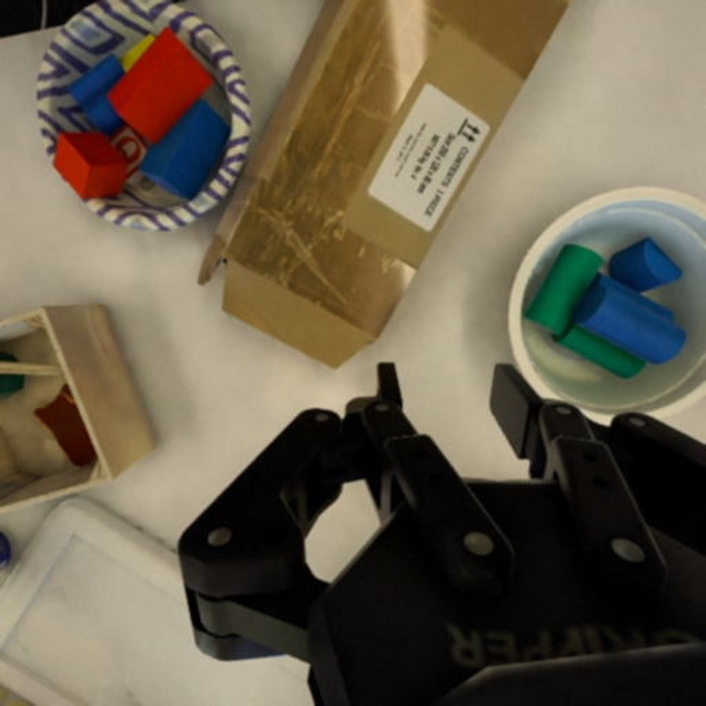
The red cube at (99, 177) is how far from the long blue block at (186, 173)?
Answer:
5.7cm
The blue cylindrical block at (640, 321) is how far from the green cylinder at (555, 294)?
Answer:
5.4cm
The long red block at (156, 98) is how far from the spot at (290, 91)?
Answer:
8.6cm
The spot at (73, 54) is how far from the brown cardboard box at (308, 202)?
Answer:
19.7cm
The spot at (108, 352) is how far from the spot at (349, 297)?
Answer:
20.5cm
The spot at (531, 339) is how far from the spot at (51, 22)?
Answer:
138.9cm
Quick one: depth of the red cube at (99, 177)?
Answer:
27.1cm
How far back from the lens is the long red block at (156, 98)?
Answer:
25.7cm
